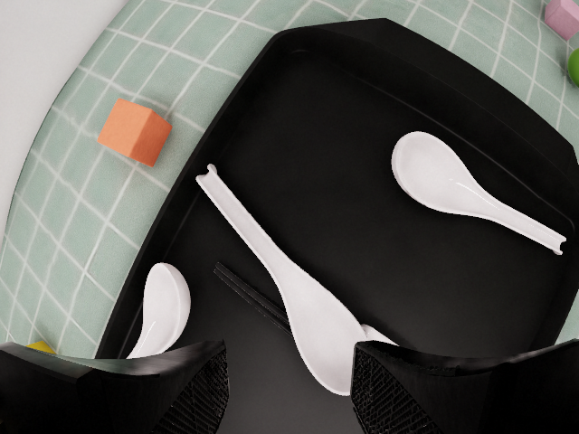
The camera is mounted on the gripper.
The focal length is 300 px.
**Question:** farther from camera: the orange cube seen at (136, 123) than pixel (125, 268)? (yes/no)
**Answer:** no

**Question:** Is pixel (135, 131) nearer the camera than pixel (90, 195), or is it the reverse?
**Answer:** pixel (135, 131)

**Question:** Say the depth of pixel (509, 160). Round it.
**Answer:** about 0.16 m

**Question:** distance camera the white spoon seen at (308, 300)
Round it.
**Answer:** about 0.17 m

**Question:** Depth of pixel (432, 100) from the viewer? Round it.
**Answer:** about 0.17 m

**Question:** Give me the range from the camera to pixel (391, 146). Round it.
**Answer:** about 0.18 m

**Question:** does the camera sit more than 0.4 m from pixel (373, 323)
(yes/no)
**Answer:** no

